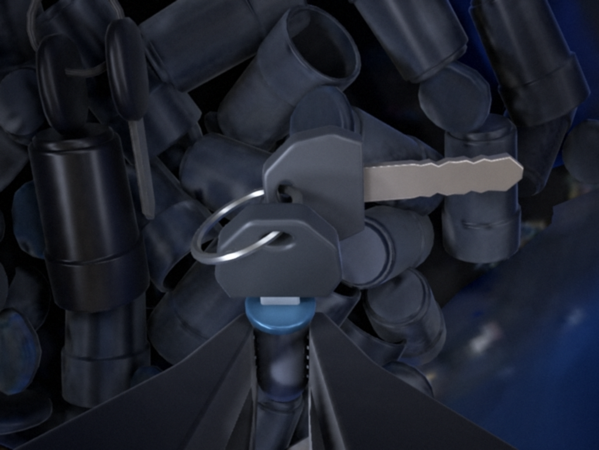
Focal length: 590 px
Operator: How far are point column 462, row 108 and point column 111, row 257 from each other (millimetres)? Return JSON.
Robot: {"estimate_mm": 107}
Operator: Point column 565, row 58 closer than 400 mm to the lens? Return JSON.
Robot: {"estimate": true}
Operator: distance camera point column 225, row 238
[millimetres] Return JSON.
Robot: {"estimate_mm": 87}
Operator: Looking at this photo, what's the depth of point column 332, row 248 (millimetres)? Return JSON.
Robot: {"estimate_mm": 87}
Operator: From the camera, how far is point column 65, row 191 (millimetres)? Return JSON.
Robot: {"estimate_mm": 139}
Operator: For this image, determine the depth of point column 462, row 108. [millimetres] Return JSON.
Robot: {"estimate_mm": 174}
